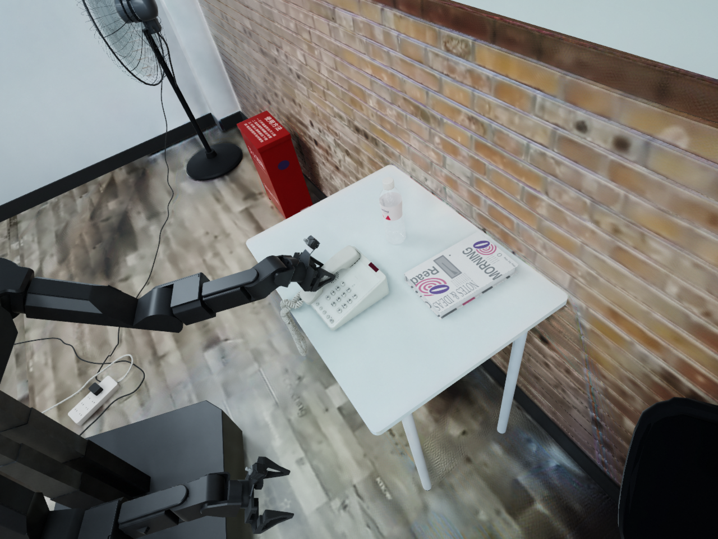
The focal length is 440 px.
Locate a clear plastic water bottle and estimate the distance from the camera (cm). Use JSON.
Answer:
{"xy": [396, 237], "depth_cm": 133.3}

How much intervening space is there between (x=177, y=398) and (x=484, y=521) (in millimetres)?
1386

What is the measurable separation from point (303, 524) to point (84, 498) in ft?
2.376

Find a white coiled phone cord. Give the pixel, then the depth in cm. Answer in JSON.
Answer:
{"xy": [288, 322], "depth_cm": 130.7}

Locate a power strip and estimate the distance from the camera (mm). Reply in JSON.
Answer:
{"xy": [111, 385], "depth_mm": 2106}

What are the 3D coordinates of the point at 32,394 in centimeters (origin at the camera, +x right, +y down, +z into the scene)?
(-161.4, 61.9, 219.2)

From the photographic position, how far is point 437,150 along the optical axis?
4.403ft

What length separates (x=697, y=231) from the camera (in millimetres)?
759

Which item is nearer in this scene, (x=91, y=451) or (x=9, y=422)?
(x=9, y=422)

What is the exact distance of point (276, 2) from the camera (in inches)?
72.08

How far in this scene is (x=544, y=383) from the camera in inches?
58.71

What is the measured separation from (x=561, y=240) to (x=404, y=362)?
1.577 ft

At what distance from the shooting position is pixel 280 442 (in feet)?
5.929

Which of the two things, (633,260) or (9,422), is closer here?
(633,260)

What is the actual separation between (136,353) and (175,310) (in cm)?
137.0

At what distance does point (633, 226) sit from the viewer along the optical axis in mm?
867

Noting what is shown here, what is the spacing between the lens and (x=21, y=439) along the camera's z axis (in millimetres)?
1131

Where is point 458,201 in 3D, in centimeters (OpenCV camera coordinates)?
(31.0, -21.2, 138.2)

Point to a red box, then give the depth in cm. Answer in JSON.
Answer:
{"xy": [281, 158], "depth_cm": 238.5}

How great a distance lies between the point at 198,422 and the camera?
1.653 meters

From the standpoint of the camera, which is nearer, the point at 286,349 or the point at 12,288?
the point at 12,288

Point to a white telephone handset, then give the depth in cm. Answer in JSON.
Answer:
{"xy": [345, 259], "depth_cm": 124.1}
